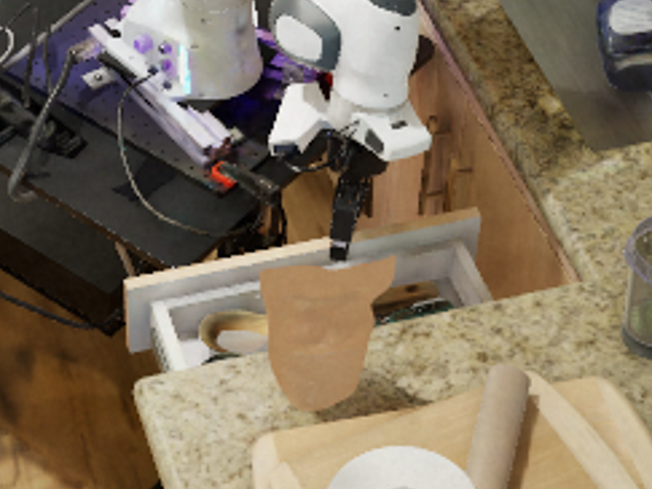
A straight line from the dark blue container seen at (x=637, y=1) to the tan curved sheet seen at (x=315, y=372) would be one hundred centimetres long.
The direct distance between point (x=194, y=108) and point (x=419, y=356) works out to fifty-six centimetres.
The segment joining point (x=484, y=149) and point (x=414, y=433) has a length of sixty-eight centimetres.
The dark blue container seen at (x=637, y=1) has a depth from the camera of two hundred seventy-six centimetres.
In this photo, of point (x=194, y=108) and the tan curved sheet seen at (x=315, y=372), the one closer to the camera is the tan curved sheet seen at (x=315, y=372).
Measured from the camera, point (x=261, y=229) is two hundred forty-eight centimetres away.
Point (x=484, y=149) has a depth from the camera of two hundred sixty centimetres.
